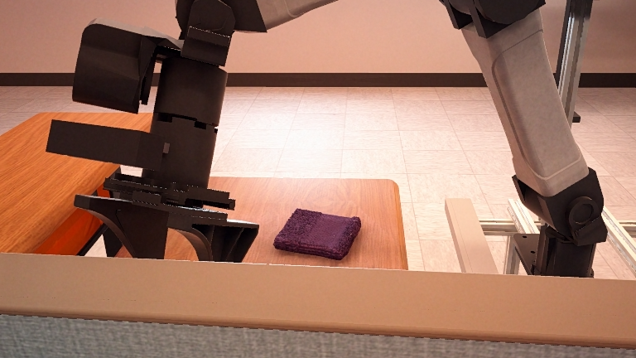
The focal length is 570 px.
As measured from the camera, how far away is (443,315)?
0.986ft

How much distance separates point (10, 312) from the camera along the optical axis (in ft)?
1.03

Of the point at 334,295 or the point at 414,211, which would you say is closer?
the point at 334,295

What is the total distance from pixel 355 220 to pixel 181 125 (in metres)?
0.41

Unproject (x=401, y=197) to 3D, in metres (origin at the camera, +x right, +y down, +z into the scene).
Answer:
(0.349, 0.078, 2.394)

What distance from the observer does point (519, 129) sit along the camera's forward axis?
0.57 metres

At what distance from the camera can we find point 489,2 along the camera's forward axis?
48.7cm

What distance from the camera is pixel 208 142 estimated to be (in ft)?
1.59

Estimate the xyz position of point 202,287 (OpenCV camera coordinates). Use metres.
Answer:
(-0.066, 0.062, 0.327)

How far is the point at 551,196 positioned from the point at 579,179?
3.5cm

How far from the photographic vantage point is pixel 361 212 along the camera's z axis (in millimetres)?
895

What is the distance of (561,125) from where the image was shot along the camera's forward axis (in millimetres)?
579

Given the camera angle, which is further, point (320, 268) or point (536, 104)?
point (536, 104)

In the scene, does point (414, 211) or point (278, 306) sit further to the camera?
point (414, 211)

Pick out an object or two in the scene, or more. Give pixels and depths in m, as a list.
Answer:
- purple folded cloth (306, 223): 0.827 m

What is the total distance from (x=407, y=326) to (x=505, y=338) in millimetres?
49

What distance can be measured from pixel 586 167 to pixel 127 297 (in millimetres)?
484

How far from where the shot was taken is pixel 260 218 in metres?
0.88
